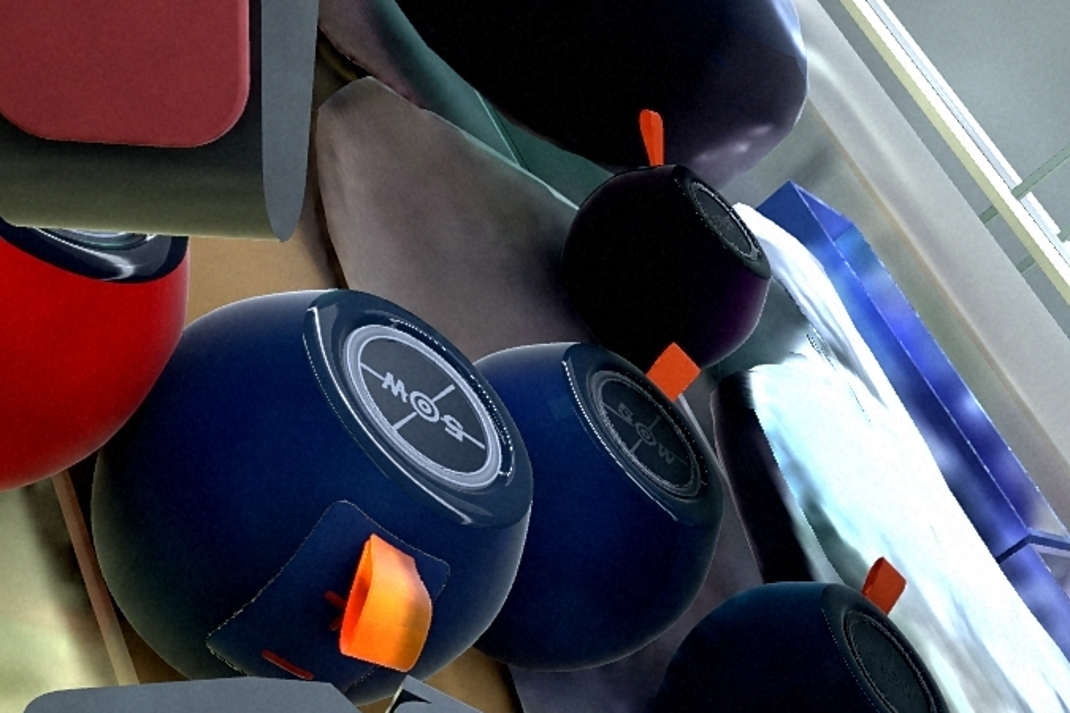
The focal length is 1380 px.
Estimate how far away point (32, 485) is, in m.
0.43
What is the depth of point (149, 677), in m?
0.40
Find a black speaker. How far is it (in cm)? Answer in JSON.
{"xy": [641, 290], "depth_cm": 80.8}
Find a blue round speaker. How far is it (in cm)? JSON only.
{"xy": [362, 539], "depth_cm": 37.7}
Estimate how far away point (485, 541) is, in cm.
40.6
